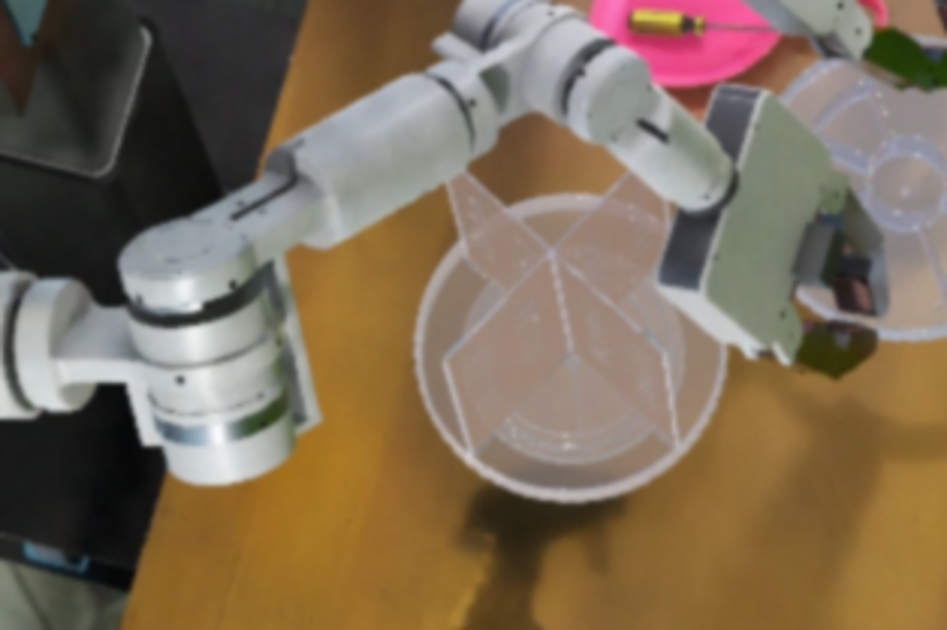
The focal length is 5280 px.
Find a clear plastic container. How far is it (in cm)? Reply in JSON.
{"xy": [589, 351], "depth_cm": 386.1}
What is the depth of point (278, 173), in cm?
336.6
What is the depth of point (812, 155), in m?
3.69
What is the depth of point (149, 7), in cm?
471.6
